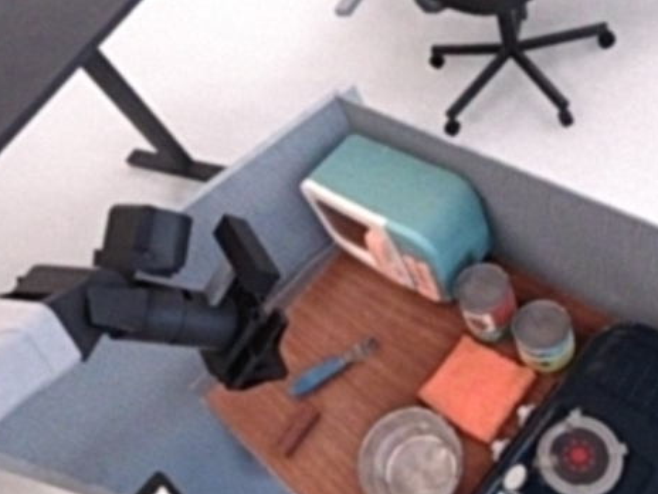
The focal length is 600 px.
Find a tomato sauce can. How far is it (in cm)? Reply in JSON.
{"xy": [480, 294], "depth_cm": 70.3}
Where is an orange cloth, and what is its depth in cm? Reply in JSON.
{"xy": [482, 378], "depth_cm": 71.6}
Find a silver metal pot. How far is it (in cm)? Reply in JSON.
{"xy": [404, 470], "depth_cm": 69.4}
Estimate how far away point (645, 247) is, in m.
0.574
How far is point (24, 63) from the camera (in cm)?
154.3
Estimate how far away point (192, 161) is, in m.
2.272
